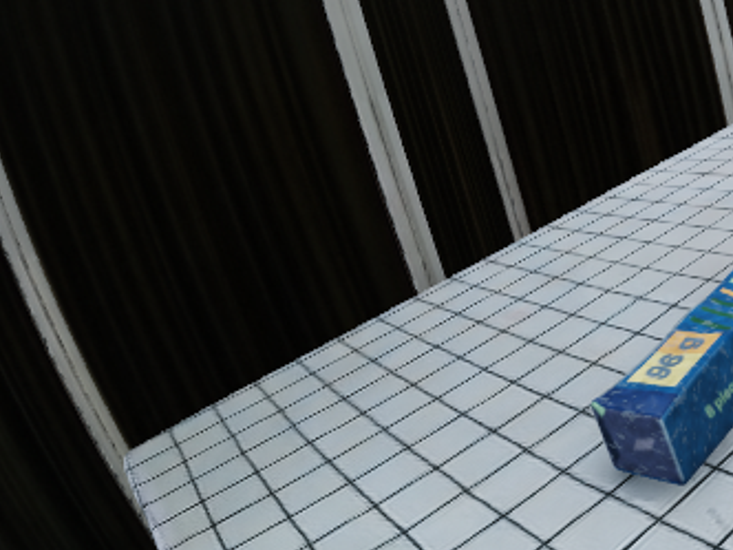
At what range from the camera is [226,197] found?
0.932m

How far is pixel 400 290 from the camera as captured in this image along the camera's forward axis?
105.5cm

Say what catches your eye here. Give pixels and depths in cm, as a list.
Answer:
- blue snack box (656, 405): 34.7 cm

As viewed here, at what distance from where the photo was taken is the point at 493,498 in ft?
1.320

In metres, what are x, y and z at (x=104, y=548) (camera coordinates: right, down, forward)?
(-0.348, 0.347, 0.847)

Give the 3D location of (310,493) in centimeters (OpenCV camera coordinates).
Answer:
(-4.2, 14.8, 47.6)

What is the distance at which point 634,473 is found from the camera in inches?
14.54

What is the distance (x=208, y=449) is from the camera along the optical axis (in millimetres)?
587

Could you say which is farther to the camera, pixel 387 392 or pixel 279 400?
pixel 279 400

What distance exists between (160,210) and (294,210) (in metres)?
0.184

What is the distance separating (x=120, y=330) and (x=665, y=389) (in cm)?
72.7

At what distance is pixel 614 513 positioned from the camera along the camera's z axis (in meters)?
0.349

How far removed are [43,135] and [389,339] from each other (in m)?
0.506

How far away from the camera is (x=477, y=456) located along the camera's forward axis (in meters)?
0.448

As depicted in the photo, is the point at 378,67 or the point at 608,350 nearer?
the point at 608,350

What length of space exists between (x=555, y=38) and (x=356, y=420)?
42.71 inches

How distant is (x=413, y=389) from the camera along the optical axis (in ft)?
1.846

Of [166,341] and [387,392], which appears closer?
[387,392]
